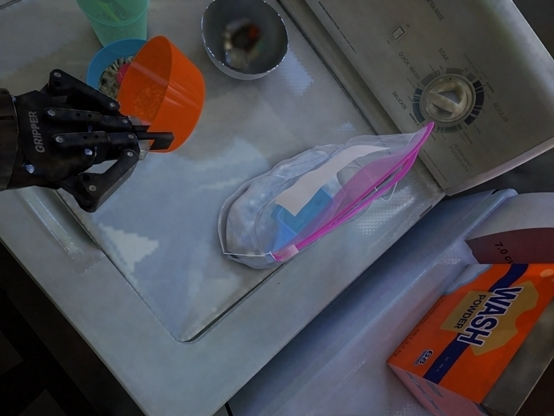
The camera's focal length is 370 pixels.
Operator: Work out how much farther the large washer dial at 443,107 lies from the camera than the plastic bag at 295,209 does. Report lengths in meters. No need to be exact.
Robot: About 0.16 metres
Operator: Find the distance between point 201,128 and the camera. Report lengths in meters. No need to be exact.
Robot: About 0.53 metres
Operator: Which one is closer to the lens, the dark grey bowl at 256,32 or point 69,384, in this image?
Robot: The dark grey bowl at 256,32
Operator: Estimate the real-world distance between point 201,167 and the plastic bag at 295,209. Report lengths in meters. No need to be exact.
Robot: About 0.21 metres
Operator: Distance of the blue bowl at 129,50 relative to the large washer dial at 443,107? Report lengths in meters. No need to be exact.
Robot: About 0.44 metres
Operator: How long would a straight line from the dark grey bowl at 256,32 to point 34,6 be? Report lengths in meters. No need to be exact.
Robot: About 0.30 metres
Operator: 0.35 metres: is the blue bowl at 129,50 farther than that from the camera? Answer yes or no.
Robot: Yes
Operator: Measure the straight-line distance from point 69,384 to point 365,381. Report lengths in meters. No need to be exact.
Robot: About 1.01 metres
